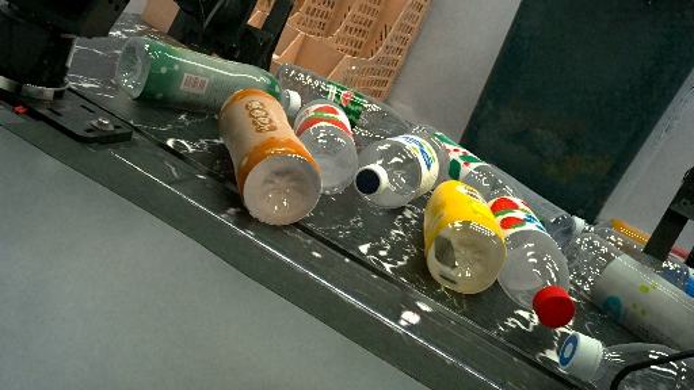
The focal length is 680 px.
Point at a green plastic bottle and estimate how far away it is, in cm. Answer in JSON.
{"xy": [178, 75], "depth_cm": 68.5}
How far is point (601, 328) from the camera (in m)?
0.670
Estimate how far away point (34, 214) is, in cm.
41.2
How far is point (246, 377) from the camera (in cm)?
35.7
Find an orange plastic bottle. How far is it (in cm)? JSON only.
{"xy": [250, 114], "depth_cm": 61.2}
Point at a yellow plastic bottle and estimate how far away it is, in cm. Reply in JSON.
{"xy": [460, 253], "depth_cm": 58.4}
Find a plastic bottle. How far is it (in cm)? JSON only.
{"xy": [420, 160], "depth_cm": 70.2}
